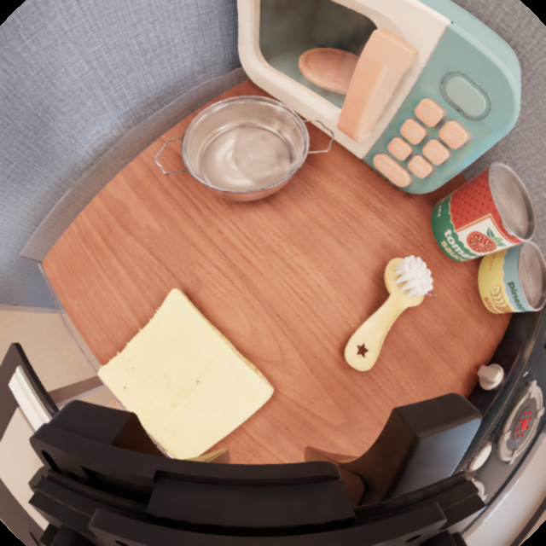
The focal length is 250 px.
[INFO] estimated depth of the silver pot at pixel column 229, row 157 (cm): 20
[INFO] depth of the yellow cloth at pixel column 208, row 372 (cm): 17
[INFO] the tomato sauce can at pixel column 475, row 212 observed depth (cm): 14
